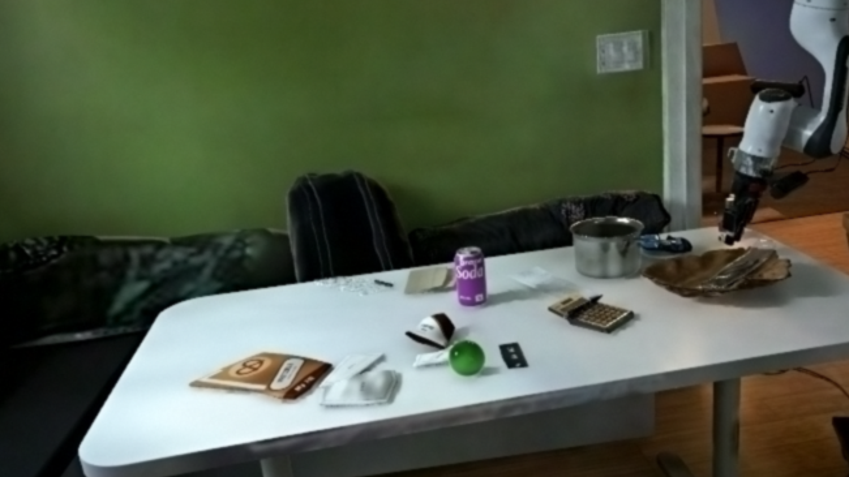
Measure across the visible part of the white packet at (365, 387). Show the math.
True size ≈ 13.1 cm
Opposite edges: (320, 392), (396, 385)
Apparent size = √((396 − 320)² + (392 − 385)²) = 76 px
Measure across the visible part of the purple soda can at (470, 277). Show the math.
True size ≈ 13.2 cm
Opposite edges: (468, 247), (473, 307)
Apparent size = √((473 − 468)² + (307 − 247)²) = 60 px
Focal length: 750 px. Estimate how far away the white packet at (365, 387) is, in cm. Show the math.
Distance from the camera = focal length × true size / apparent size = 750 × 13.1 / 76 = 129.3 cm
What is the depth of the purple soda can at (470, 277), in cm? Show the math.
Distance from the camera = focal length × true size / apparent size = 750 × 13.2 / 60 = 165.0 cm
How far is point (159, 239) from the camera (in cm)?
228.4
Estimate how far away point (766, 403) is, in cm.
256.3
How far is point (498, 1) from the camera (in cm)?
235.5
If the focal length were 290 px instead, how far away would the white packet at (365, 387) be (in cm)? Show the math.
Distance from the camera = focal length × true size / apparent size = 290 × 13.1 / 76 = 50.0 cm
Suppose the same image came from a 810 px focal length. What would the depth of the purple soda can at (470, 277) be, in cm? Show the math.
Distance from the camera = focal length × true size / apparent size = 810 × 13.2 / 60 = 178.2 cm
